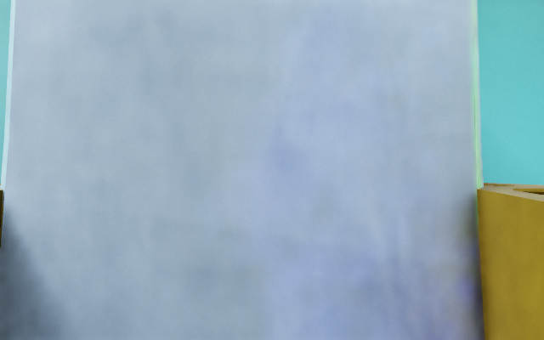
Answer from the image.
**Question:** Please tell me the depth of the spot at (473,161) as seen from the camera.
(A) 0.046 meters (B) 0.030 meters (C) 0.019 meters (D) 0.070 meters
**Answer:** (D)

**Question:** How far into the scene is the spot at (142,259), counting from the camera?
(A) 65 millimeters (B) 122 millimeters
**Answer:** (A)

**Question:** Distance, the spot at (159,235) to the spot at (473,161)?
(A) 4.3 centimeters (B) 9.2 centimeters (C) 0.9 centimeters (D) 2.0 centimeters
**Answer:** (A)

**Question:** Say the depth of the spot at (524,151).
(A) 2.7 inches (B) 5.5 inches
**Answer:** (B)

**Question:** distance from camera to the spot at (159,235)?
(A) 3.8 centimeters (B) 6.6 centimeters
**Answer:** (B)

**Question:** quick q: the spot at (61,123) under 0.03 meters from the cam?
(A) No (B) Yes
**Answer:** (A)

